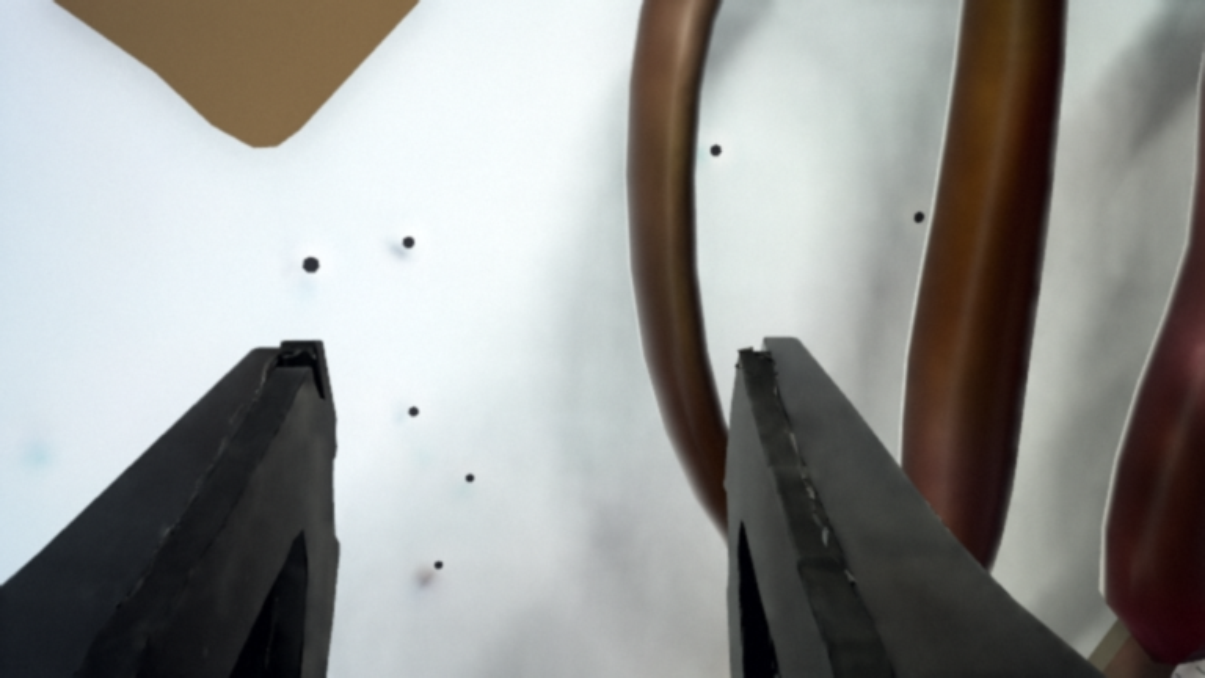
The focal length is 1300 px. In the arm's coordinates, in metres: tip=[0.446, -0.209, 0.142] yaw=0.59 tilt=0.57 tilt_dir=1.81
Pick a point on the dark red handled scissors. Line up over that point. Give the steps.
Dark red handled scissors: pixel (987, 331)
Going straight down, the gripper lands at: (431, 228)
Offset right in the picture ~ 0.060 m
Offset up in the picture ~ -0.007 m
Picture right, in the arm's axes = (cos(yaw), sin(yaw)) = (cos(0.59), sin(0.59)) = (0.831, 0.556)
Picture up, in the arm's axes = (-sin(yaw), cos(yaw)) = (-0.556, 0.831)
Move = offset right * picture right + offset up * picture up = 0.060 * (0.831, 0.556) + (-0.007) * (-0.556, 0.831) = (0.054, 0.028) m
New position = tip + move = (0.446, -0.209) + (0.054, 0.028) = (0.500, -0.181) m
Length of the move = sqrt(0.054**2 + 0.028**2) = 0.061 m
Lined up to begin with (within 0.02 m)? 0.061 >= 0.02, so no
